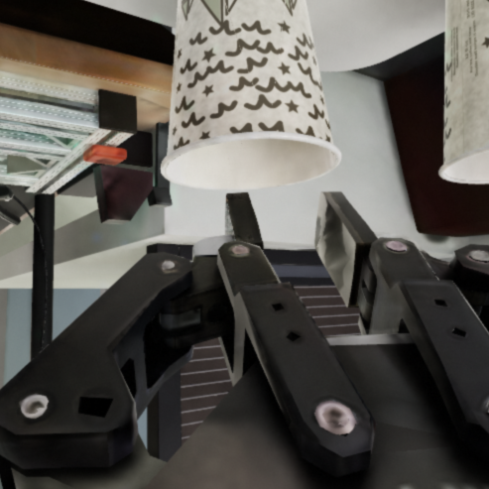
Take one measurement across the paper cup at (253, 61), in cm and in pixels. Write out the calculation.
True size: about 6.5 cm
Endpoints: (173, 61), (317, 61)
Size in the image = 317 - 173 = 144 px
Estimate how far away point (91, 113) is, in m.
0.461
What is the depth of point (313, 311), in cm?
89.9
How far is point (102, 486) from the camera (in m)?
0.078
